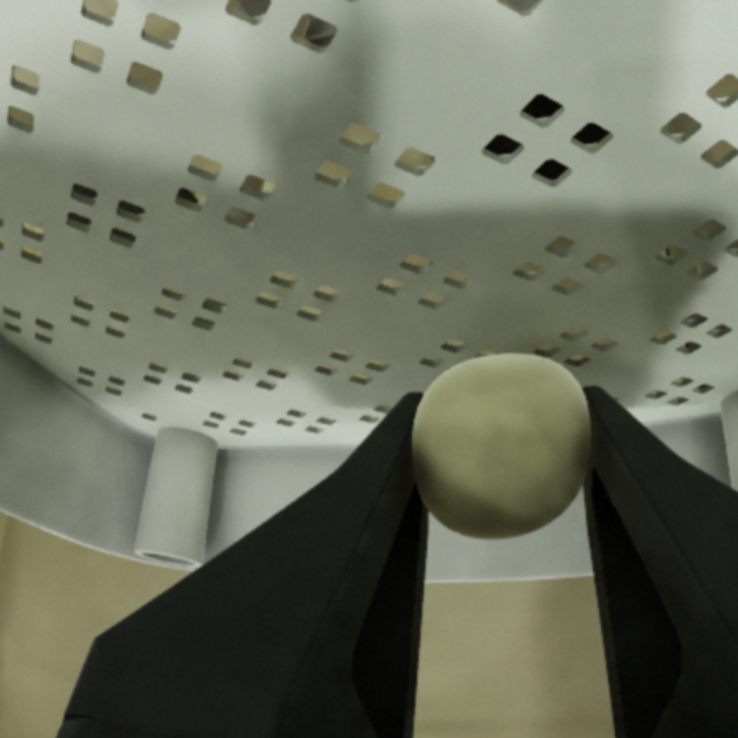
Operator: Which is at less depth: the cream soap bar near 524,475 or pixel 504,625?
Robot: The cream soap bar near 524,475
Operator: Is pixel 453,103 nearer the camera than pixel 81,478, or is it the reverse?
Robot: Pixel 453,103
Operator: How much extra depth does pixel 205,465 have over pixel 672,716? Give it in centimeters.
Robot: 12.4 cm
